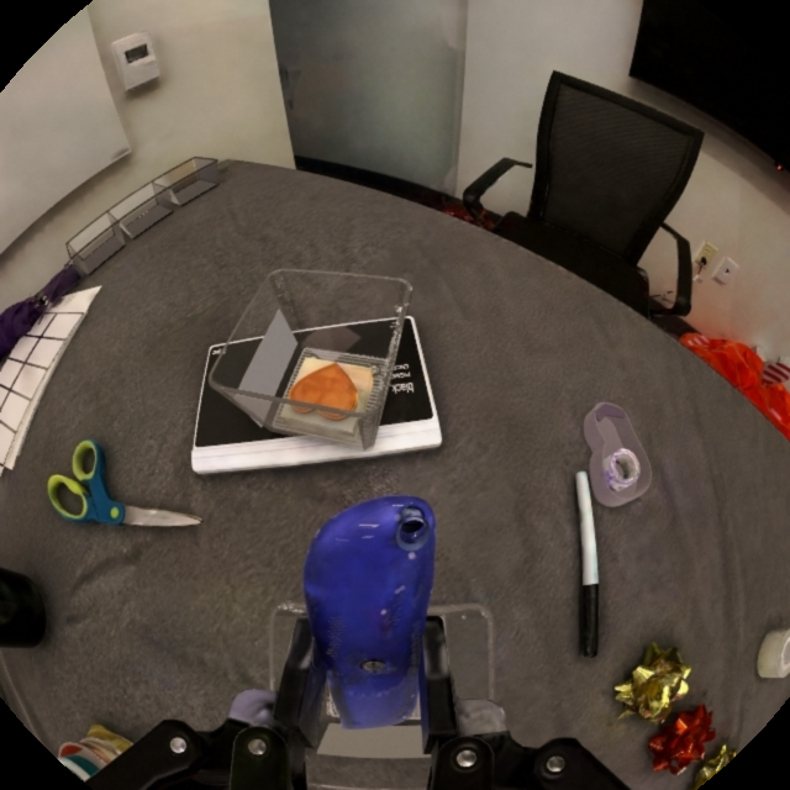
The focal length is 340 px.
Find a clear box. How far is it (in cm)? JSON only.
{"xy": [294, 316], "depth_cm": 24.9}
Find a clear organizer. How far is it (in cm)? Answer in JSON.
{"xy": [141, 219], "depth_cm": 43.4}
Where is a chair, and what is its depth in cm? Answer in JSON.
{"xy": [630, 194], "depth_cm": 67.7}
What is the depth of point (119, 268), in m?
0.407
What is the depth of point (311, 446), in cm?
23.6
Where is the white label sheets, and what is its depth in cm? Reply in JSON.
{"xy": [25, 375], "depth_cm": 29.6}
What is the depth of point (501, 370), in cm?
28.6
